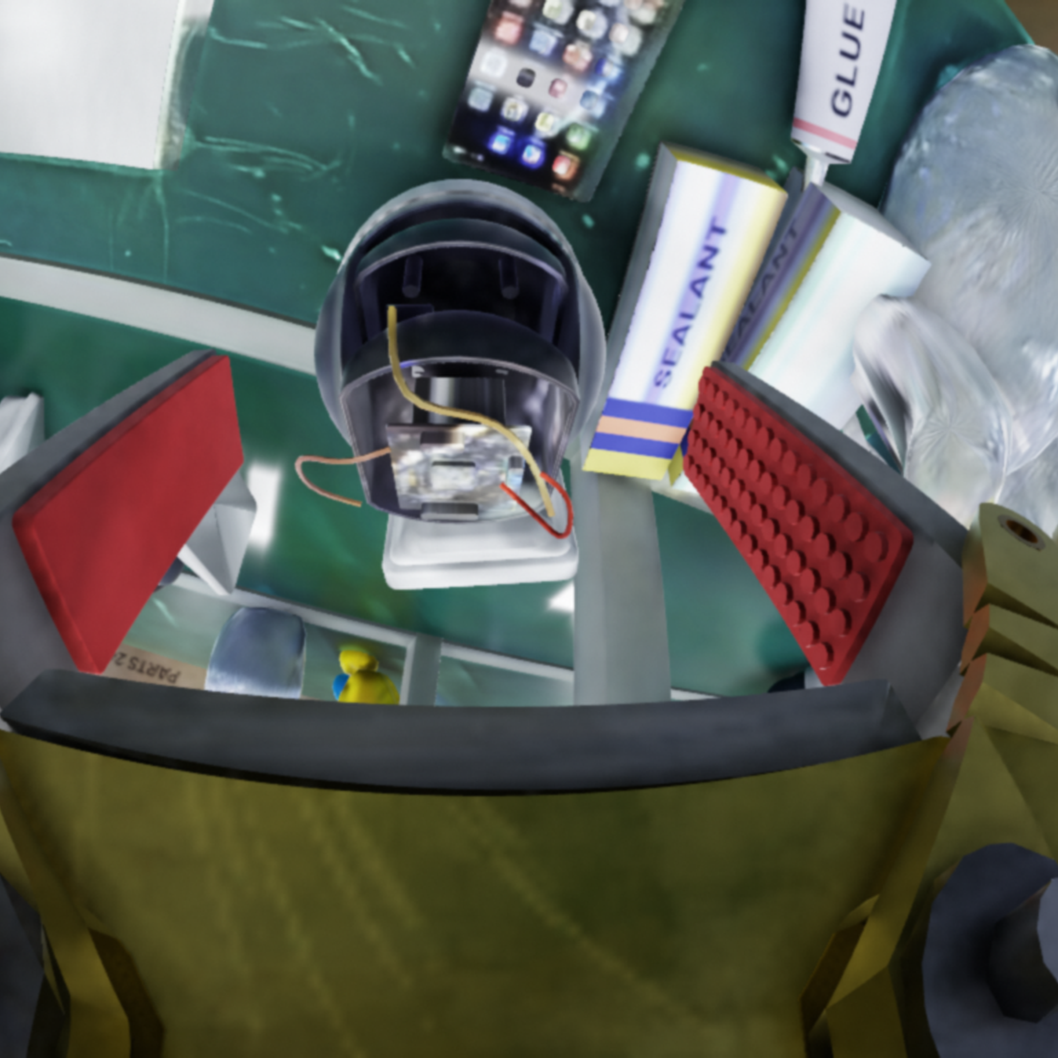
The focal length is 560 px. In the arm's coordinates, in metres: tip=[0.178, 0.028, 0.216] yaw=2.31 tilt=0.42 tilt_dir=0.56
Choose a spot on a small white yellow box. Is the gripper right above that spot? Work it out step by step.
Small white yellow box: at (675, 255)
Where the gripper would land: (497, 124)
Offset right in the image ≈ 0.091 m
Offset up in the image ≈ -0.048 m
Image right, in the arm's axes = (cos(yaw), sin(yaw)) = (cos(2.31), sin(2.31)) = (-0.674, 0.739)
Image up, in the arm's axes = (-sin(yaw), cos(yaw)) = (-0.739, -0.674)
Move = offset right × image right + offset up × image up = 0.091 × (-0.674, 0.739) + (-0.048) × (-0.739, -0.674) = (-0.026, 0.100) m
New position = tip + move = (0.178, 0.028) + (-0.026, 0.100) = (0.152, 0.128) m
Distance to move = √((-0.026)² + 0.100²) = 0.103 m
Lined up (within 0.02 m)? 0.103 ≥ 0.02, so no
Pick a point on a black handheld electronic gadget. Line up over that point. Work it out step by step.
Black handheld electronic gadget: at (557, 105)
Where the gripper would land: (497, 124)
Offset right in the image ≈ 0.027 m
Offset up in the image ≈ 0.013 m
Image right, in the arm's axes = (cos(yaw), sin(yaw)) = (cos(2.31), sin(2.31)) = (-0.674, 0.739)
Image up, in the arm's axes = (-sin(yaw), cos(yaw)) = (-0.739, -0.674)
Move = offset right × image right + offset up × image up = 0.027 × (-0.674, 0.739) + 0.013 × (-0.739, -0.674) = (-0.028, 0.011) m
New position = tip + move = (0.178, 0.028) + (-0.028, 0.011) = (0.150, 0.039) m
Distance to move = √((-0.028)² + 0.011²) = 0.030 m
Lined up before the move (within 0.02 m)? 0.030 ≥ 0.02, so no
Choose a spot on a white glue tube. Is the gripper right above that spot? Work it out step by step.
White glue tube: at (831, 137)
Where the gripper would land: (497, 124)
Offset right in the image ≈ 0.157 m
Offset up in the image ≈ 0.034 m (measured parallel to the ground, though from here the point appears below the landing spot)
Image right, in the arm's axes = (cos(yaw), sin(yaw)) = (cos(2.31), sin(2.31)) = (-0.674, 0.739)
Image up, in the arm's axes = (-sin(yaw), cos(yaw)) = (-0.739, -0.674)
Move = offset right × image right + offset up × image up = 0.157 × (-0.674, 0.739) + 0.034 × (-0.739, -0.674) = (-0.131, 0.093) m
New position = tip + move = (0.178, 0.028) + (-0.131, 0.093) = (0.047, 0.121) m
Distance to move = √((-0.131)² + 0.093²) = 0.161 m
Lined up (within 0.02 m)? 0.161 ≥ 0.02, so no
